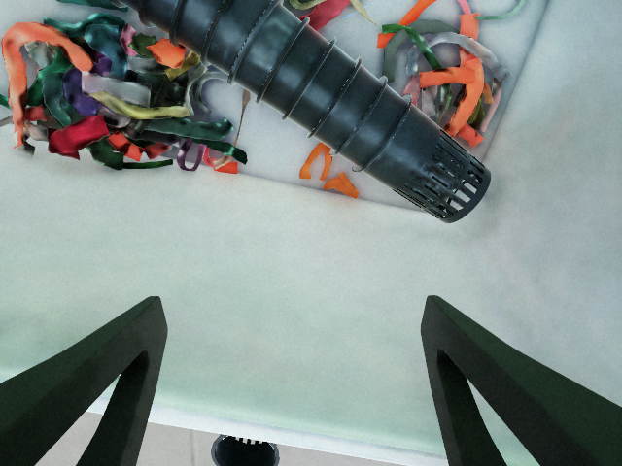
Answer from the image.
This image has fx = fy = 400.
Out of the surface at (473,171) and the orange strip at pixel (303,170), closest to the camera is the surface at (473,171).
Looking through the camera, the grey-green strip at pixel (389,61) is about 36.2 cm away.
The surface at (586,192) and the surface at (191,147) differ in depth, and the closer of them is the surface at (586,192).
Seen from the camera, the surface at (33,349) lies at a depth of 17.4 cm.
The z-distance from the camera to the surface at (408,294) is 27.7 cm.
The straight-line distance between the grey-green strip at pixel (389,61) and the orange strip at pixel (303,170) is 12.8 cm.
